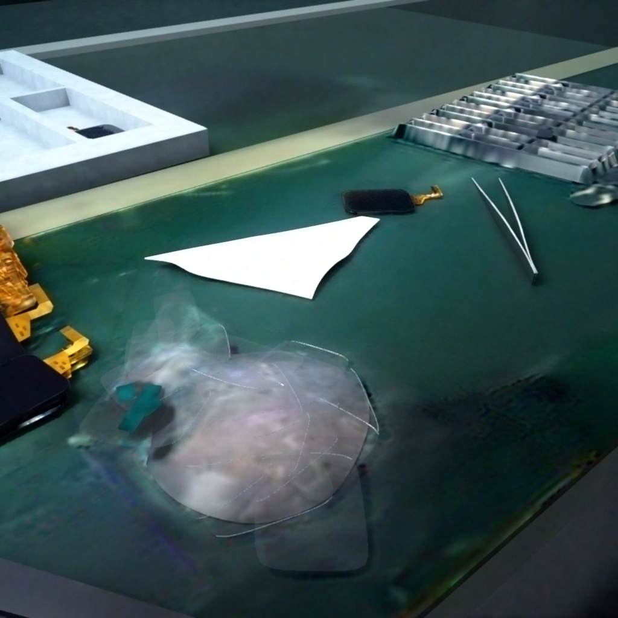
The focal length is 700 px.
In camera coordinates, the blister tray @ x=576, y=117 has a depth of 55.9 cm.
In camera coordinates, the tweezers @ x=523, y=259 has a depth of 36.7 cm.
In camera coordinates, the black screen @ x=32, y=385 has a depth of 27.4 cm.
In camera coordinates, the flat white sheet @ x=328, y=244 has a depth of 38.6 cm.
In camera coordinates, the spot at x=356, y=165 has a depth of 49.7 cm.
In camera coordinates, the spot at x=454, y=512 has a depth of 22.9 cm.
